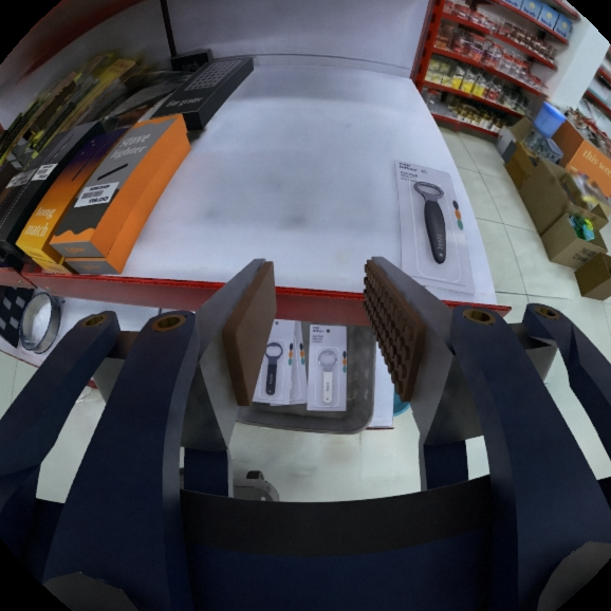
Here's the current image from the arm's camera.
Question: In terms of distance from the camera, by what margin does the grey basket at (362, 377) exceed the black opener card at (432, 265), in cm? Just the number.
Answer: 24.4

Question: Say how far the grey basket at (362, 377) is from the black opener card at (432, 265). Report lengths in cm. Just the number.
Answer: 29.2

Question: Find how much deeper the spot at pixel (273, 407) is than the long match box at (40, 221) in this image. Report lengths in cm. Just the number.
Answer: 29.0

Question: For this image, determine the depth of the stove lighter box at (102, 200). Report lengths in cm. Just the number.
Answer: 17.5

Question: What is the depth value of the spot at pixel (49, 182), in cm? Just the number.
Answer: 18.8

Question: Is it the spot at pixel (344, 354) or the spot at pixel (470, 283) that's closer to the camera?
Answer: spot at pixel (470, 283)

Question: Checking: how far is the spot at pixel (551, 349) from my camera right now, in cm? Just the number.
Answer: 3.6

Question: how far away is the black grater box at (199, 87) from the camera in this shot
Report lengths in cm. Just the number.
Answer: 30.0

